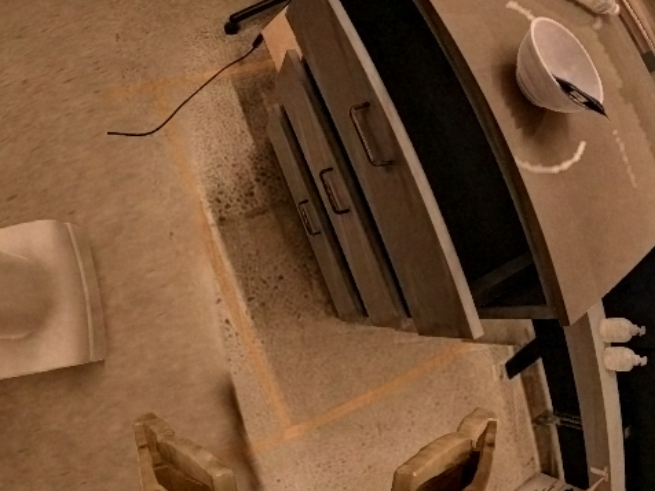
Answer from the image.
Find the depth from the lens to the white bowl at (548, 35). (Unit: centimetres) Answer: approx. 39.6 centimetres
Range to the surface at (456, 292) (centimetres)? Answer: approx. 48.6 centimetres
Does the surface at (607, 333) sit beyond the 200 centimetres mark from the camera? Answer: no
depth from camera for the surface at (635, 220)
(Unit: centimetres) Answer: approx. 47.1 centimetres
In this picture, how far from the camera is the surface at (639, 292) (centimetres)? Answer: approx. 84.4 centimetres
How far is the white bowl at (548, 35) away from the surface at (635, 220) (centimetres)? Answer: approx. 30.9 centimetres
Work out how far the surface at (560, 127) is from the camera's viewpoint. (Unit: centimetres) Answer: approx. 43.8 centimetres
